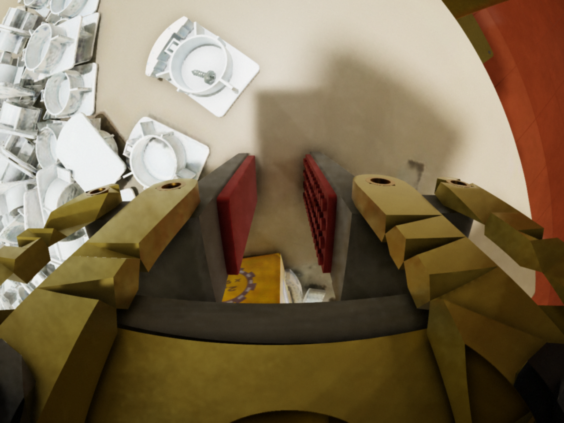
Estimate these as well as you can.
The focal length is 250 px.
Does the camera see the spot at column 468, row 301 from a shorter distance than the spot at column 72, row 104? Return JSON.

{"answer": true}

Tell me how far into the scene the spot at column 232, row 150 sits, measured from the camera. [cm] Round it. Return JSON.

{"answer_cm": 11}

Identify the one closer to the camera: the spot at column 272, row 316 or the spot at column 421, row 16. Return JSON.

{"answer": "spot at column 272, row 316"}

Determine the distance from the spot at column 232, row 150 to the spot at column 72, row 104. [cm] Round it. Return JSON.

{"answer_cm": 9}

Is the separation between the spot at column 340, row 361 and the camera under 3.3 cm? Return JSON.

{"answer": true}

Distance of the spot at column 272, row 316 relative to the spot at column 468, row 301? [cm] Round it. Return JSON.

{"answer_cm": 2}

